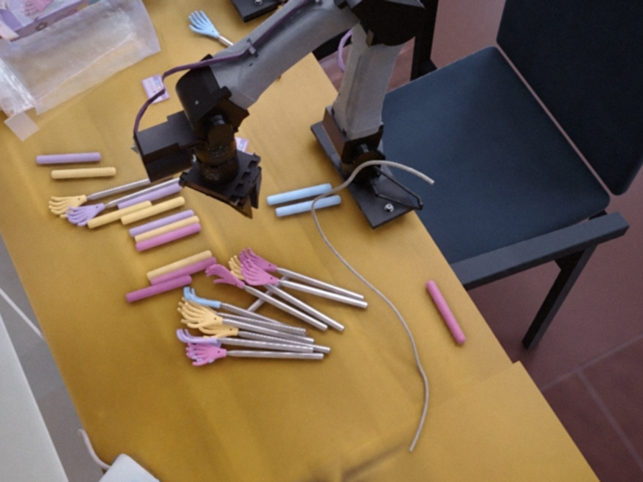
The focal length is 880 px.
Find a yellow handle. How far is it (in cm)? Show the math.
Pixel: (130, 219)
Opposite edges: (121, 220), (184, 200)
Size in pixels = √((184 − 121)² + (220 − 200)²) = 66 px
Physical size ≈ 10.3 cm
Depth = focal length × physical size ÷ size in pixels = 880 × 10.3 ÷ 66 = 137.3 cm
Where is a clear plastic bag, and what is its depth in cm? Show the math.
Pixel: (126, 56)
Opposite edges: (12, 131), (137, 48)
Size in pixels = √((137 − 12)² + (131 − 48)²) = 150 px
Physical size ≈ 25.4 cm
Depth = focal length × physical size ÷ size in pixels = 880 × 25.4 ÷ 150 = 149.0 cm
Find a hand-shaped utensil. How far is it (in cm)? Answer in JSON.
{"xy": [207, 351], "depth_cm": 128.4}
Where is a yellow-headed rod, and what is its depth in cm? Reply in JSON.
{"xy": [209, 318], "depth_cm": 129.3}
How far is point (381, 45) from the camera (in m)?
1.07
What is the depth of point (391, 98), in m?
1.82
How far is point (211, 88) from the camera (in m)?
1.04
